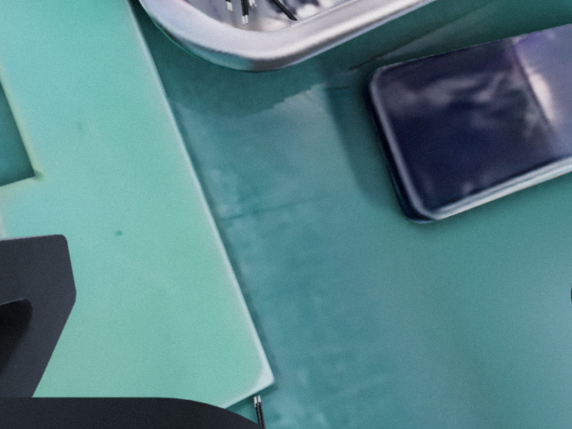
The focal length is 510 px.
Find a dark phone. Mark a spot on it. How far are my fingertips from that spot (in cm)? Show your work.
Where the fingertips would meet: pixel (323, 266), depth ≈ 10.0 cm
Dark phone: pixel (561, 79), depth ≈ 25.9 cm
Ahead = object depth - fingertip depth = 25.9 - 10.0 = 15.9 cm
Right of the fingertips ≈ 12.1 cm
Down from the fingertips ≈ -7.0 cm
Straight-line distance = sqrt(ahead^2 + right^2 + down^2) = sqrt(15.9^2 + 12.1^2 + (-7.0)^2) = 21.2 cm
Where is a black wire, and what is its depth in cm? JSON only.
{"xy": [244, 5], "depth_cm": 19.9}
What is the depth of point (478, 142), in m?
0.236
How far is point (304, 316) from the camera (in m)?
0.207
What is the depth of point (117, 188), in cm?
18.6
